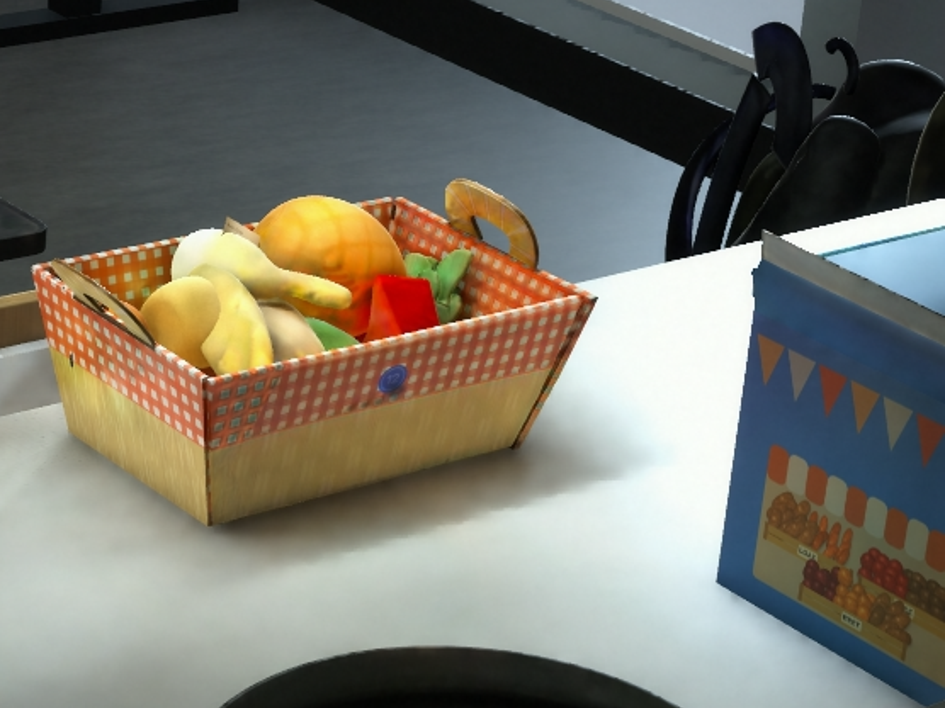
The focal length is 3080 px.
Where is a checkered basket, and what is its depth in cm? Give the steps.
Pixel: (441, 411)
Edge pixels: (63, 406), (598, 300)
Size in the image = sqrt((598 - 63)**2 + (406 - 300)**2) = 545 px
True size ~ 30.8 cm
Depth = focal length * true size / size in the image = 3080 * 30.8 / 545 = 174.1 cm
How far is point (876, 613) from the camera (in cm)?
155.1
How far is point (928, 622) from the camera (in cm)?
152.2
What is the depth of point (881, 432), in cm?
152.4
